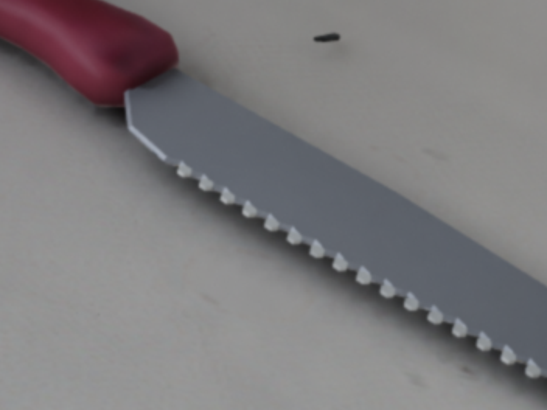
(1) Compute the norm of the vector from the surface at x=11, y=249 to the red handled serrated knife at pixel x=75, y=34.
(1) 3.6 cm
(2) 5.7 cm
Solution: (1)
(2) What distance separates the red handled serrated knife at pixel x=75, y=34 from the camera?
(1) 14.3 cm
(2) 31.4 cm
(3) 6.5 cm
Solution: (2)
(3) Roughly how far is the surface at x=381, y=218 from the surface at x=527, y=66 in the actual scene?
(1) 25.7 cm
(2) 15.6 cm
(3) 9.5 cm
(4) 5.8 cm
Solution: (4)
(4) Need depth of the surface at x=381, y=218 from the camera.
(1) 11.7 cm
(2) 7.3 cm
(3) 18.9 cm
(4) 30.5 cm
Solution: (4)
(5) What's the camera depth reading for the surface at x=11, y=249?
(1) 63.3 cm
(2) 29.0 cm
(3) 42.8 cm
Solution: (2)
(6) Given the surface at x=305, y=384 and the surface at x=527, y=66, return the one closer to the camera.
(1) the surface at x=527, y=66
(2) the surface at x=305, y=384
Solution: (2)
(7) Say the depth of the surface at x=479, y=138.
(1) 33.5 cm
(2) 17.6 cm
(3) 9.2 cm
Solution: (1)
